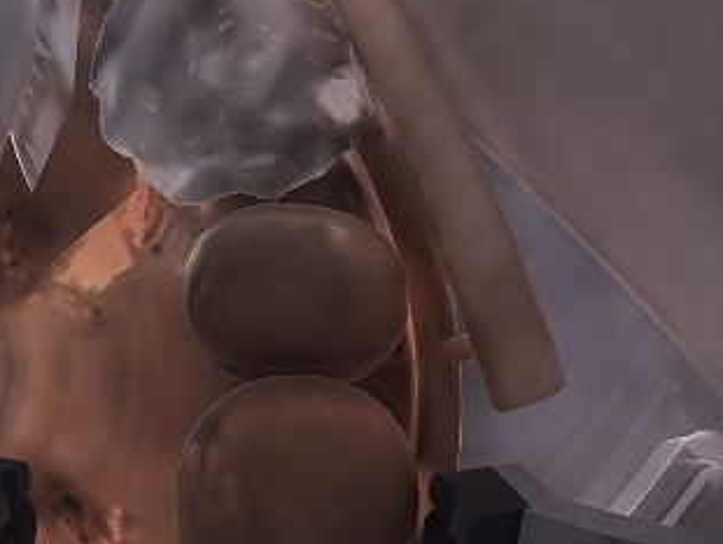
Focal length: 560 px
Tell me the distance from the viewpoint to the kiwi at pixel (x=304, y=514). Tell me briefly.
81 mm.
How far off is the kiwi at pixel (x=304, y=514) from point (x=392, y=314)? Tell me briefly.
~41 mm
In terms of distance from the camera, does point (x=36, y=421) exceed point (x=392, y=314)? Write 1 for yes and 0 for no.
1
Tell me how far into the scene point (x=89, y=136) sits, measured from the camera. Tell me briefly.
Estimated at 149 mm.
